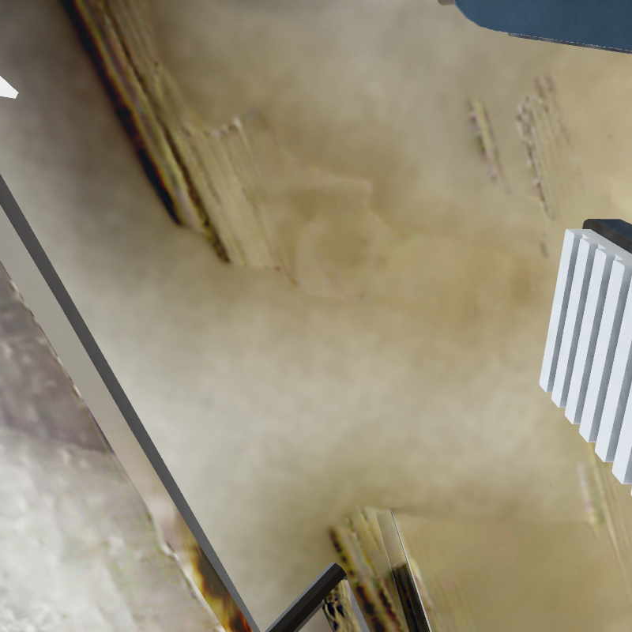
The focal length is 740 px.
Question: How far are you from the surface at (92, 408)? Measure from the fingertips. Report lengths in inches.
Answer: 4.9 inches.

